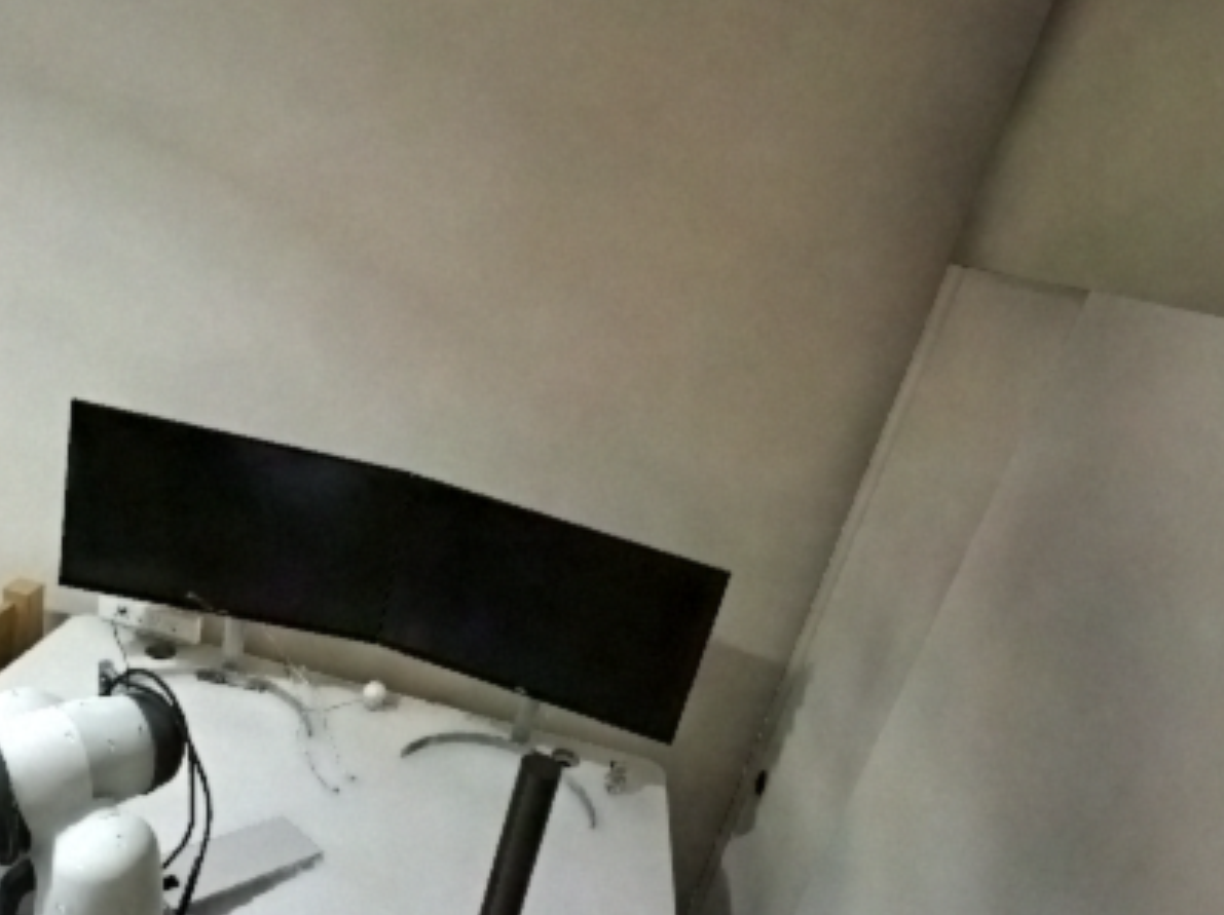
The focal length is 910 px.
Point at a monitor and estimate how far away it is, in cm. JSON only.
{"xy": [547, 583], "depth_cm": 169.8}
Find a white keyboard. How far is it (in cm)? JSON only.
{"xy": [279, 854], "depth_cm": 148.1}
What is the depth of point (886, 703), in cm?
147.0
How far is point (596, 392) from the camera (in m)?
1.761
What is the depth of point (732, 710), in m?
1.998
